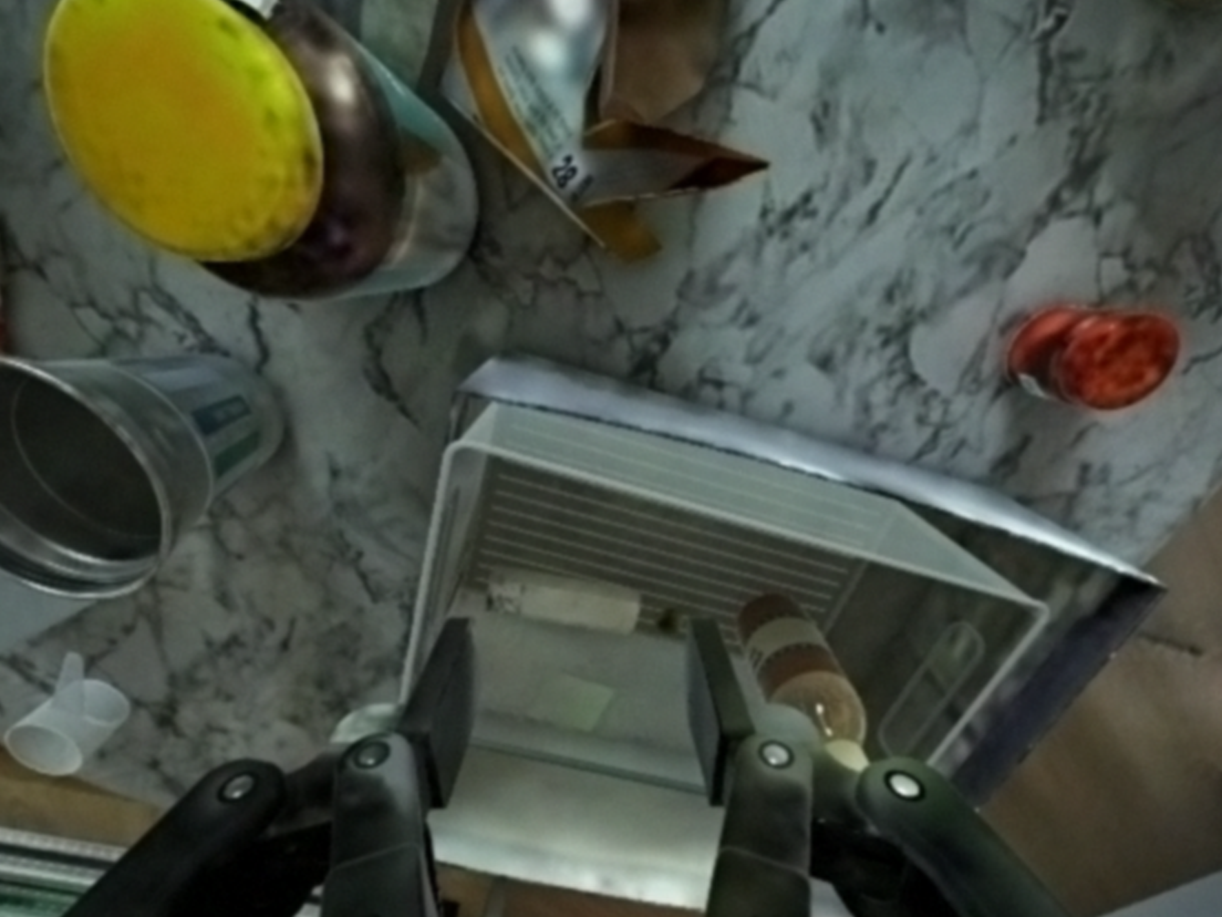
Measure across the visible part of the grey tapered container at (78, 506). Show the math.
True size ≈ 9.7 cm
Edge pixels: (84, 599), (86, 358)
Apparent size = √((86 − 84)² + (599 − 358)²) = 241 px
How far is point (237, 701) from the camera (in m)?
0.414
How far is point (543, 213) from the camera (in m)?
0.274
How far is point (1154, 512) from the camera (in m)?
0.347
